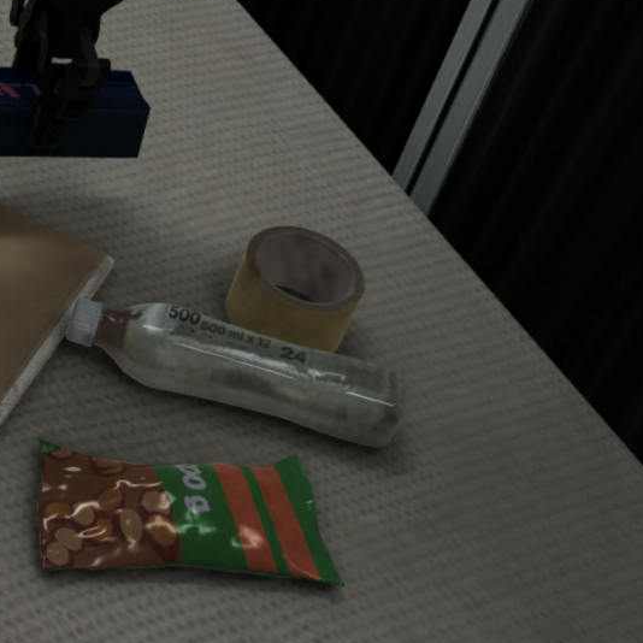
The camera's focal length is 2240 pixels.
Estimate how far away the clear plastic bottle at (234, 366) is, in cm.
153.3
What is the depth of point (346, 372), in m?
1.536
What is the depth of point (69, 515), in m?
1.408
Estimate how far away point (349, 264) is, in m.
1.619
